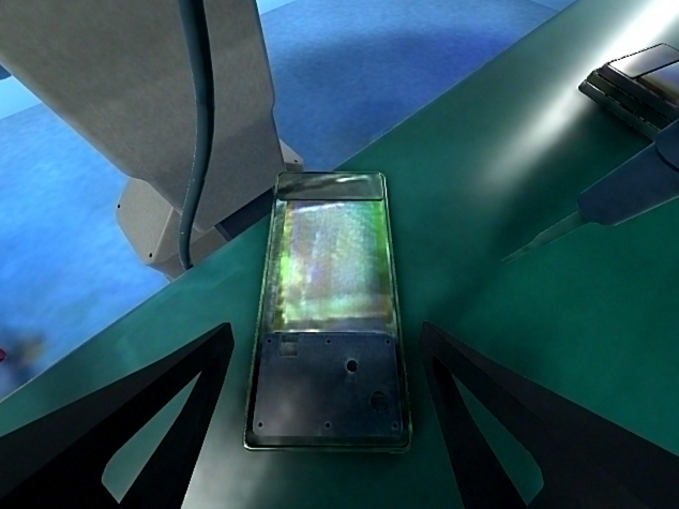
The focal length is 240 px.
Query: Distance from the end of the fingers to the spot at pixel (379, 236), please. In meters, please.
Result: 0.072
Query: What's the remaining forward stroke to the spot at pixel (15, 8)? In meters, please.
Result: 0.095
Query: Should the gripper go up or down in the onboard camera view so it's aimed squarely at the spot at pixel (576, 76)?
Result: up
Query: By how much, and which way, is the spot at pixel (576, 76) off to the side of the gripper? In meters, please. Use signs: + is right.
Result: 0.249
Query: Along the approach axis only, how far from the fingertips to the spot at pixel (576, 76)? In meters, please.
Result: 0.209
Query: Distance and direction, both horizontal and vertical, from the gripper's aim to the spot at pixel (15, 8)? In meters, please. Positive means right and up.
Result: [-0.175, 0.147]
